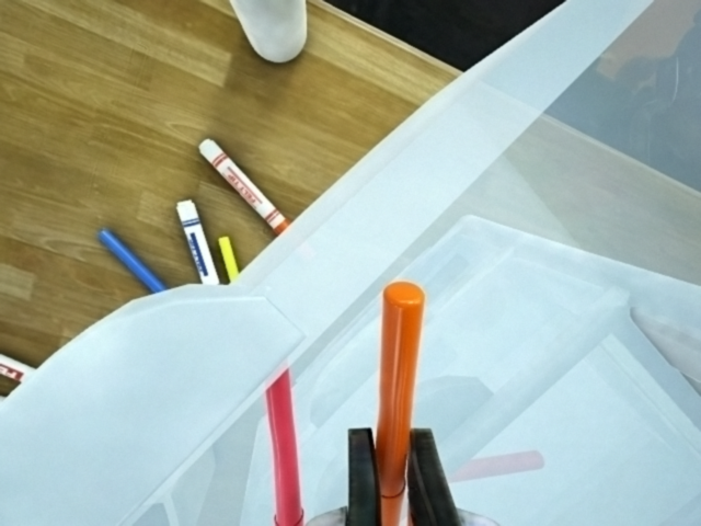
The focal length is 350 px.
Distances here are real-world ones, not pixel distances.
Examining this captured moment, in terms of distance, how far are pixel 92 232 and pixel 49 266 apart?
0.05m

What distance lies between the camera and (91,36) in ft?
0.93

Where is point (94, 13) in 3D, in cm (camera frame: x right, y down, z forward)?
(-20.2, -19.7, 27.8)

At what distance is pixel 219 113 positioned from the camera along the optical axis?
0.30 metres

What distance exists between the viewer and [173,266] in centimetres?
33.4

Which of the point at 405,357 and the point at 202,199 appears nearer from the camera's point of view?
the point at 405,357

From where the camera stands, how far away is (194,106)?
11.89 inches

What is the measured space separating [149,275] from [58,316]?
10.0 centimetres

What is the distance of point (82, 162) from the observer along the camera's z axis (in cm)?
30.4

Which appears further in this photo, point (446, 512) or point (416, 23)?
point (416, 23)

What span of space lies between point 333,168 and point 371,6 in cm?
88.5

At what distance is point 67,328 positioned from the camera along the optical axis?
0.34m

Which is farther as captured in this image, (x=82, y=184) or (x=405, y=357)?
(x=82, y=184)

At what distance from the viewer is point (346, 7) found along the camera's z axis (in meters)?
0.96

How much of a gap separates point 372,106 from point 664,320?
0.27 m

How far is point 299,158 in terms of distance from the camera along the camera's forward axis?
0.32 metres

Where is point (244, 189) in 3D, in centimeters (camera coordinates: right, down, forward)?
(-9.3, -6.5, 30.8)

